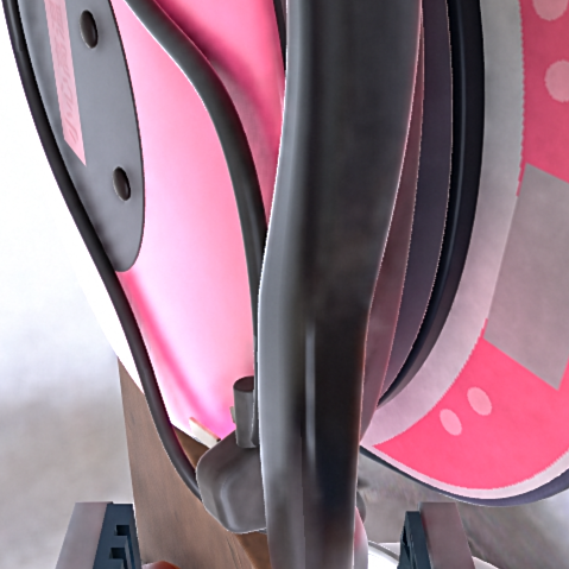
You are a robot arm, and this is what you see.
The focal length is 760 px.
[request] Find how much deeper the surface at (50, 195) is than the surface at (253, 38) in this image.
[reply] Approximately 0.226 meters.
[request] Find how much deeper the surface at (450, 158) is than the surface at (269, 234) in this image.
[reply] Approximately 0.073 meters.
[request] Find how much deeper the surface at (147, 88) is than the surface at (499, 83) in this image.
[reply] Approximately 0.036 meters.
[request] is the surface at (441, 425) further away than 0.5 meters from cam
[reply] Nope
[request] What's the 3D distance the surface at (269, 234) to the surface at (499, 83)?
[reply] 0.095 meters or so.
